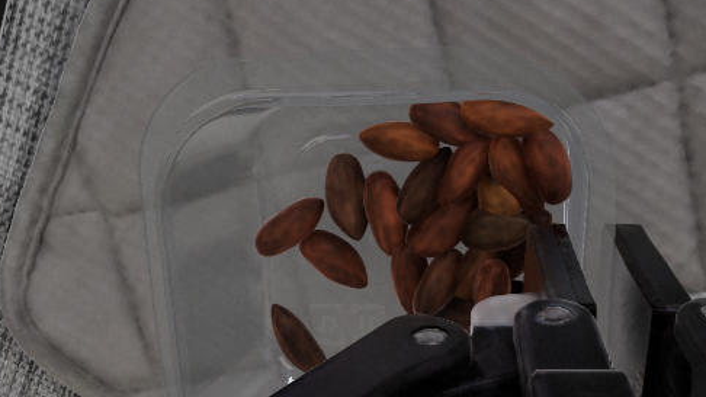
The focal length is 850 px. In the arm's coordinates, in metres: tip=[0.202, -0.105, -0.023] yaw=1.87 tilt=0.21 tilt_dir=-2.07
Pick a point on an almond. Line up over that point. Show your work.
Almond: at (342, 189)
Where the gripper would land: (574, 216)
Offset right in the picture ≈ -0.049 m
Offset up in the picture ≈ 0.015 m
Picture right, in the arm's axes = (cos(yaw), sin(yaw)) = (cos(1.87), sin(1.87)) = (-0.295, 0.956)
Picture up, in the arm's axes = (-sin(yaw), cos(yaw)) = (-0.956, -0.295)
Move = offset right × picture right + offset up × picture up = -0.049 × (-0.295, 0.956) + 0.015 × (-0.956, -0.295) = (0.000, -0.051) m
Goal = tip + move = (0.202, -0.105) + (0.000, -0.051) = (0.202, -0.156) m
Length of the move = √(0.000² + (-0.051)²) = 0.051 m
Lined up before moving (within 0.02 m)? 0.051 ≥ 0.02, so no
